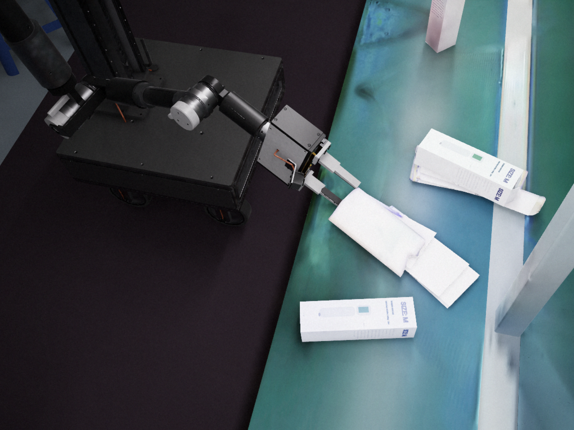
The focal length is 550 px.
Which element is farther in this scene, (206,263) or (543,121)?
(206,263)

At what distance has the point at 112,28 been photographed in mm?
1463

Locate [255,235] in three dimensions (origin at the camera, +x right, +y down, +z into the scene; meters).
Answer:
(-0.106, 0.068, 1.835)

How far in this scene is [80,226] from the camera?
191.3 cm

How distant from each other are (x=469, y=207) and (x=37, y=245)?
4.885ft

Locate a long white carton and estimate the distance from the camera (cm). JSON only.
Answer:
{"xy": [347, 314], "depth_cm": 84.0}

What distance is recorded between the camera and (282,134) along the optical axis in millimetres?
886

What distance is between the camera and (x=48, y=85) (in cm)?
105.9

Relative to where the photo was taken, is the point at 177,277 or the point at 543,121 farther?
the point at 177,277

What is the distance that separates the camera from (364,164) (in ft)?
3.419

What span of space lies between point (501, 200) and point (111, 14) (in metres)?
1.127

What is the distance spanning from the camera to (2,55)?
89.69 inches

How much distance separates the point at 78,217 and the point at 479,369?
1521mm

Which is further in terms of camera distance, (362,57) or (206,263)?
(206,263)

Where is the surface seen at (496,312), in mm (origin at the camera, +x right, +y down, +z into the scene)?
(331, 154, 865)

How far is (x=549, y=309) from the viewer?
86.6 cm

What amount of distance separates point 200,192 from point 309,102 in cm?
77.0

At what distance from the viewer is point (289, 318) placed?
2.926 feet
